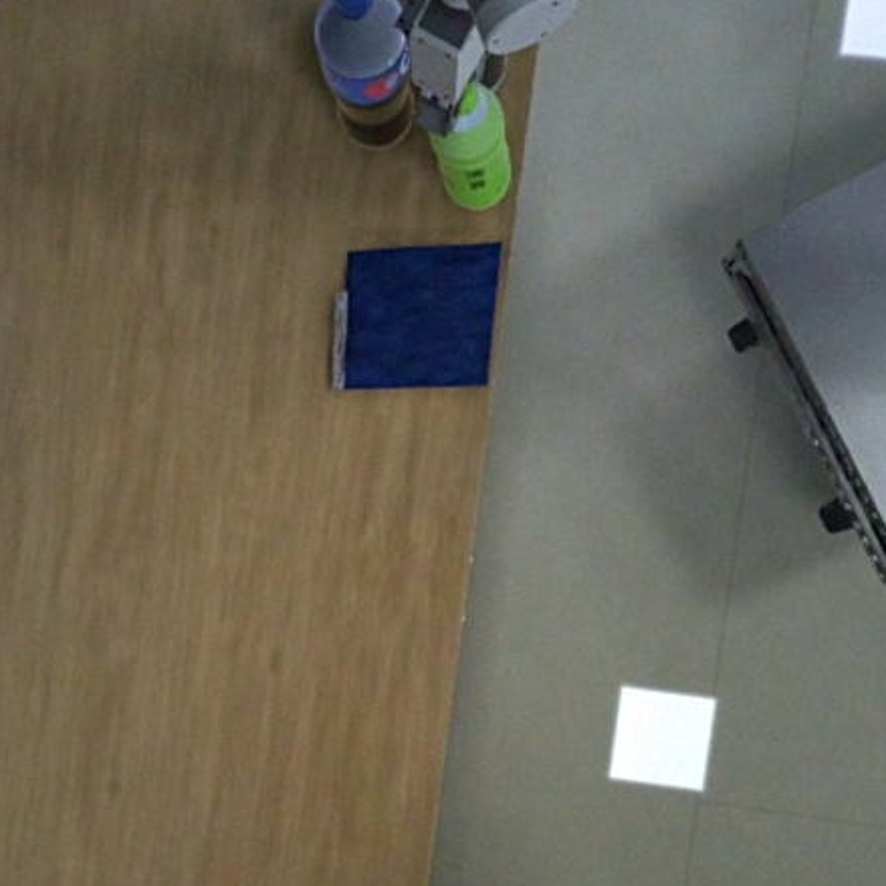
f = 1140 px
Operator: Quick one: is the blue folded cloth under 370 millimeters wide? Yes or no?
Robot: Yes
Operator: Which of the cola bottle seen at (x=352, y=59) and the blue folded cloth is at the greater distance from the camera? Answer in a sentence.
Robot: The more distant is the blue folded cloth.
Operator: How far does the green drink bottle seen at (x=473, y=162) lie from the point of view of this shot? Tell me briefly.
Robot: 1079 millimeters or so.
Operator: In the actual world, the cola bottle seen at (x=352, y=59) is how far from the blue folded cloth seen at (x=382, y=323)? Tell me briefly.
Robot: ~288 millimeters
